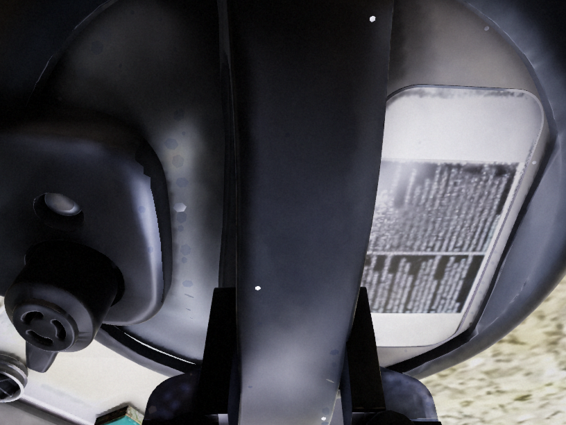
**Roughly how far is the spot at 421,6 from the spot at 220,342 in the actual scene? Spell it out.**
Ten centimetres.

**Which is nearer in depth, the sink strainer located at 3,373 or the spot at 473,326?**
The spot at 473,326.

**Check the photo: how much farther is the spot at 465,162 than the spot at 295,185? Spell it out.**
Four centimetres.

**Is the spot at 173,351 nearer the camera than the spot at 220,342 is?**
No.

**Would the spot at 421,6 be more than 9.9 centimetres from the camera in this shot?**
Yes.

